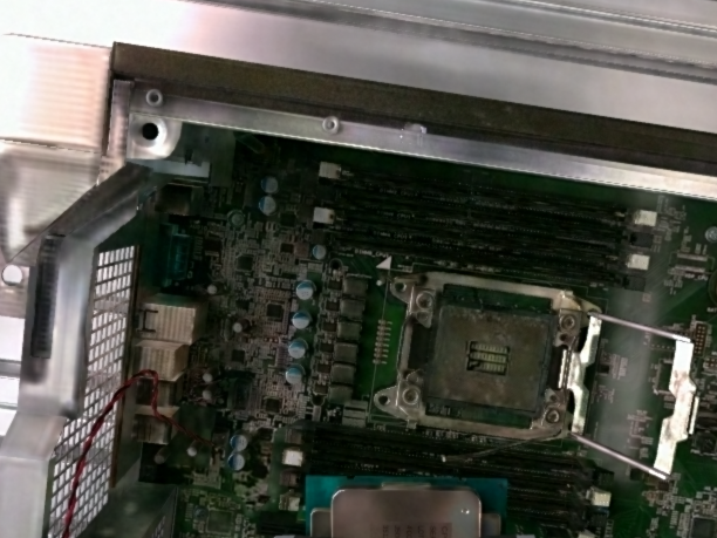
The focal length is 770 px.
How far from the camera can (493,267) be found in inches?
14.41

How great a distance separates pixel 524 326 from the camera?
1.209ft

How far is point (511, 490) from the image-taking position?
0.378 m

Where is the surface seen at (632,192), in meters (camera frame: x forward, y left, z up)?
(0.365, -0.132, 0.037)

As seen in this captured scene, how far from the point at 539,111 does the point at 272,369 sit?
0.210 meters

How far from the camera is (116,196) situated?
22.7 cm

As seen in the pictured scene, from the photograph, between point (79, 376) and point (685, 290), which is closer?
point (79, 376)

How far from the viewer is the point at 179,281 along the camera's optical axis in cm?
37.3

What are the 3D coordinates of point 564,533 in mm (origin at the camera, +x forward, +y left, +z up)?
(367, -99, -128)

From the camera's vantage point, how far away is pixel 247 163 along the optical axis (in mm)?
367

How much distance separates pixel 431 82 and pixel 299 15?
76mm

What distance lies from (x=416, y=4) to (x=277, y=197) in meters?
0.118

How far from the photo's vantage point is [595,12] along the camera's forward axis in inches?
14.93

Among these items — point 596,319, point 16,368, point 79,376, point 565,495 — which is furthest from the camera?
point 16,368

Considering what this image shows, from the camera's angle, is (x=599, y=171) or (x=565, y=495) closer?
(x=599, y=171)

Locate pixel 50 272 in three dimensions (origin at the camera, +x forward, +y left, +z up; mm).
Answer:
(235, 91, -1)

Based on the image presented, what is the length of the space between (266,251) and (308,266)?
0.021 m

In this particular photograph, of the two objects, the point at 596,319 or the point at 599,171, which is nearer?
the point at 599,171

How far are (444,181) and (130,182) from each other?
0.178 metres

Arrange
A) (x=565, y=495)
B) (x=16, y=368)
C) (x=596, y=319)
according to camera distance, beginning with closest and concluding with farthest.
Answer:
(x=596, y=319), (x=565, y=495), (x=16, y=368)

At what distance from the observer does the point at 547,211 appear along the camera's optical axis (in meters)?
0.367

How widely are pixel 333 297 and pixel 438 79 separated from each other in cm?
12.1

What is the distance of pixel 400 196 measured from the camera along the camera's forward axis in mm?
367
